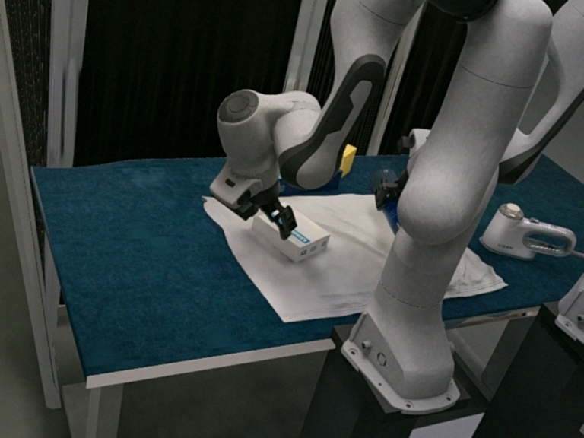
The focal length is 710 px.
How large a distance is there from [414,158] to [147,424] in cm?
107.9

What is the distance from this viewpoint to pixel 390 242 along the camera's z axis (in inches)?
61.72

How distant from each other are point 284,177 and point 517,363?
775mm

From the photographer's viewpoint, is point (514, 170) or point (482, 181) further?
point (514, 170)

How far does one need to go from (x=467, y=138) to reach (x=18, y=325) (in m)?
1.610

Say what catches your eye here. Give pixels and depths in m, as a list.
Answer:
- white handheld steamer (507, 231): 1.619 m

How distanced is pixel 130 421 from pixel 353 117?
1211 millimetres

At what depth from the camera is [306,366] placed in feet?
7.335

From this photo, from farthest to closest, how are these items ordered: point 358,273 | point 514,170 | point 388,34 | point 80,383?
point 80,383 > point 358,273 > point 514,170 > point 388,34

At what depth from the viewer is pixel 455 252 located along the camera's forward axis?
112.0 cm

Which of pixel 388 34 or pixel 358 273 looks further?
pixel 358 273

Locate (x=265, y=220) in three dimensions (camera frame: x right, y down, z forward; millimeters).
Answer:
(-56, 4, 1463)

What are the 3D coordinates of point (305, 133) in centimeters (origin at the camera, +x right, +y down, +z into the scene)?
(2.1, -13.6, 112.2)

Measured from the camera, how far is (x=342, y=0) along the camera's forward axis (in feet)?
3.389

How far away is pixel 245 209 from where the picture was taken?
1.238m

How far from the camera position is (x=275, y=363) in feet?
7.282

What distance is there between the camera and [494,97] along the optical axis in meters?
0.949

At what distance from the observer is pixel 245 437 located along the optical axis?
195.1cm
